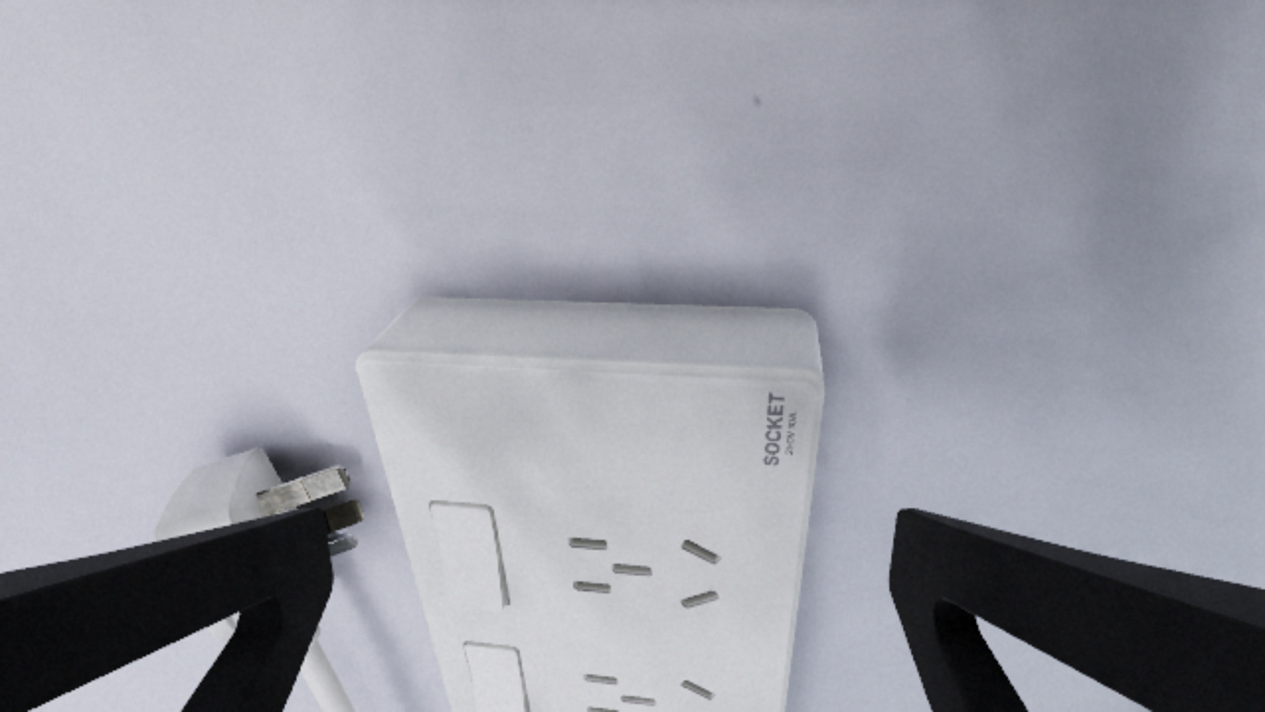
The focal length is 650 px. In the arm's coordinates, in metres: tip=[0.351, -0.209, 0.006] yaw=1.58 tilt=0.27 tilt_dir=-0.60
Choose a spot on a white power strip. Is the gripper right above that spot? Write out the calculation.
White power strip: at (631, 578)
Going straight down, the gripper lands at: (632, 458)
Gap right in the picture ≈ 0.000 m
Gap up in the picture ≈ -0.031 m
Picture right, in the arm's axes = (cos(yaw), sin(yaw)) = (cos(1.58), sin(1.58)) = (-0.009, 1.000)
Picture up, in the arm's axes = (-sin(yaw), cos(yaw)) = (-1.000, -0.009)
Move = gap right * picture right + gap up * picture up = 0.000 * (-0.009, 1.000) + (-0.031) * (-1.000, -0.009) = (0.031, 0.000) m
Target = tip + move = (0.351, -0.209) + (0.031, 0.000) = (0.382, -0.209) m
Distance to move = sqrt(0.031^2 + 0.000^2) = 0.031 m
Lined up (within 0.02 m)? 0.031 >= 0.02, so no
